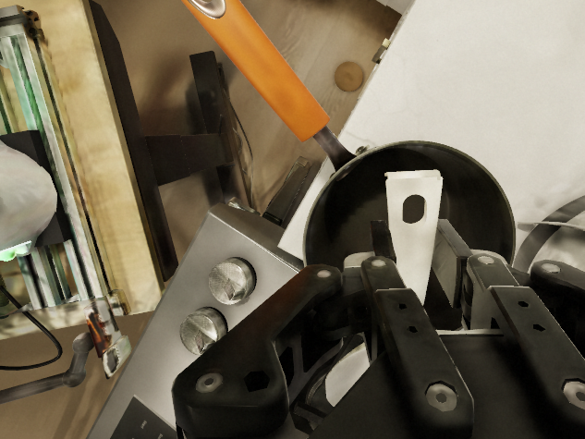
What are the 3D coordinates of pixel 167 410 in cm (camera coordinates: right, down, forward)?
(-14.4, 22.7, 50.0)

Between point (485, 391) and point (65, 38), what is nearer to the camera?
point (485, 391)

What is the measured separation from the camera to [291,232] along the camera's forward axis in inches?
16.50

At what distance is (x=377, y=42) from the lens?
116.7 cm

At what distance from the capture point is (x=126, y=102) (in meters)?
0.66

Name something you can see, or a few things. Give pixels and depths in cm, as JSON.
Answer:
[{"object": "dark rectangular block", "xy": [298, 176], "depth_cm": 91.5}, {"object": "range knob", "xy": [237, 274], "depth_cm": 42.0}]

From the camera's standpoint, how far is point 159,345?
49.3 cm

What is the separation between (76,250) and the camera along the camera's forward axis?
643 mm

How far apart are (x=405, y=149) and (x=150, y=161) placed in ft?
1.68

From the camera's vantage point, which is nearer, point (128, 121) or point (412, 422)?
point (412, 422)

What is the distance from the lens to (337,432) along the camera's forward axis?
0.240 ft

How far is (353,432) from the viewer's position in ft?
0.24

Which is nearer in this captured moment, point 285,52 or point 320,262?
point 320,262

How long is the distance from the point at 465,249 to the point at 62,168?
2.057 ft

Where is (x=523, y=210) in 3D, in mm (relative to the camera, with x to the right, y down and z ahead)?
(258, -10, 381)

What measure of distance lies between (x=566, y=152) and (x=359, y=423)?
418 millimetres

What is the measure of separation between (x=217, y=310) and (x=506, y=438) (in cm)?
41.5

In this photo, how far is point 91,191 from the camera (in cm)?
64.9
